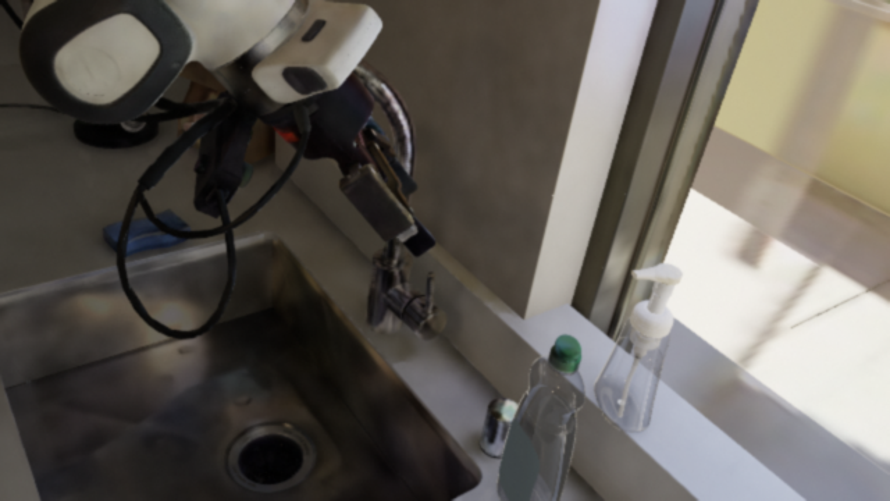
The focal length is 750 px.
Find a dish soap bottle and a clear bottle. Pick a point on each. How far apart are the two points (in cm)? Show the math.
Dish soap bottle: at (536, 465), depth ≈ 73.7 cm
Clear bottle: at (630, 359), depth ≈ 74.9 cm
Offset across the image ≈ 14.1 cm
Depth offset = 74.9 - 73.7 = 1.2 cm
Distance = √(offset across the image² + depth offset²) = √(14.1² + 1.2²) = 14.2 cm
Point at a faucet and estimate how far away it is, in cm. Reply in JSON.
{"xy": [387, 309], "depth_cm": 99.3}
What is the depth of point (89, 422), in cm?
103.8
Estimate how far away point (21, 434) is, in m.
1.001
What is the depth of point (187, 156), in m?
1.350
